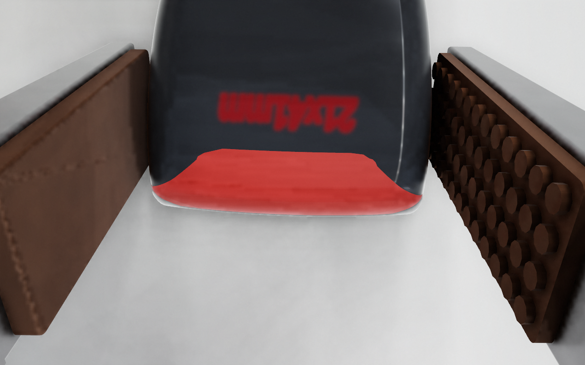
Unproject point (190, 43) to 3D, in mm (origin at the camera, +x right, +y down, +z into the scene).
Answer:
(-17, -23, 80)

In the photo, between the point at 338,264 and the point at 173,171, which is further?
the point at 338,264

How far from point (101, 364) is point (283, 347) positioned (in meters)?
0.045

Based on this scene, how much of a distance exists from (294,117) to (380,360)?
0.231ft

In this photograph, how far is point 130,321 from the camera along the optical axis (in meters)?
0.119

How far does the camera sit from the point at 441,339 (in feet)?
0.390

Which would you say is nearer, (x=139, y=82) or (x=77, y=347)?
(x=139, y=82)

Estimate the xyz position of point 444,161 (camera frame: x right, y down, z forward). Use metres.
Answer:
(0.027, -0.004, 0.086)

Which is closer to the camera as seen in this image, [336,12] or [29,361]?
[336,12]

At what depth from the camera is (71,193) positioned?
61mm

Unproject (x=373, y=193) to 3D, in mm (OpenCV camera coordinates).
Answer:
(14, 2, 83)

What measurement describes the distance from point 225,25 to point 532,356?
10.5 centimetres

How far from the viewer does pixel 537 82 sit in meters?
0.114

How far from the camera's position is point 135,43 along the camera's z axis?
0.374 feet

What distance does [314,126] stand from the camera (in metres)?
0.079

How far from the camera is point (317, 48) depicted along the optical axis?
80 millimetres

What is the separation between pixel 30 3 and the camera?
11.4 cm

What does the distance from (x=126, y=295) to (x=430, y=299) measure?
0.074 m

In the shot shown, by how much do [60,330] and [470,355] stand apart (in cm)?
10.0

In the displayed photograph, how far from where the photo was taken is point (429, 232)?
11.7 cm
